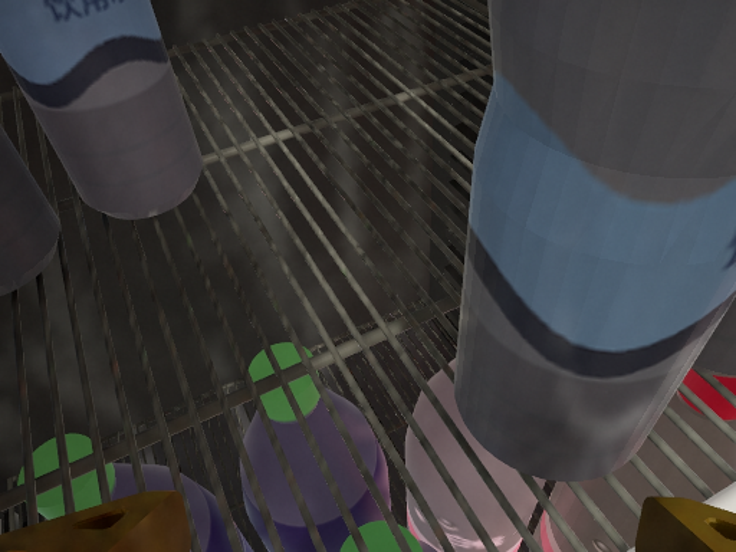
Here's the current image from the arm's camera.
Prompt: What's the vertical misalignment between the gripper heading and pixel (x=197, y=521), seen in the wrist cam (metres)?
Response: It's 0.16 meters down.

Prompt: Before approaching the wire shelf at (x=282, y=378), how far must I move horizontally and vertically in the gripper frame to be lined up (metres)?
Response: It's 0.04 meters left and 0.03 meters down.

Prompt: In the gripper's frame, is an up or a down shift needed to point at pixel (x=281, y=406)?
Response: Go down.

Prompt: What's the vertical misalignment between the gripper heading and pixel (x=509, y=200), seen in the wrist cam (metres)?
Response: It's 0.05 meters up.

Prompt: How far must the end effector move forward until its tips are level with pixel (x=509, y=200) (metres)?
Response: Around 0.03 meters forward.

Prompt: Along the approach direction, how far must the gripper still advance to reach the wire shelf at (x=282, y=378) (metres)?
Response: 0.09 meters along the approach axis.

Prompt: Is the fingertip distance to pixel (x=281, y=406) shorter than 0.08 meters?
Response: no

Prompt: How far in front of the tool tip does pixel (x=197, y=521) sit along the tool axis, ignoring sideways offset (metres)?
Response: 0.14 meters.

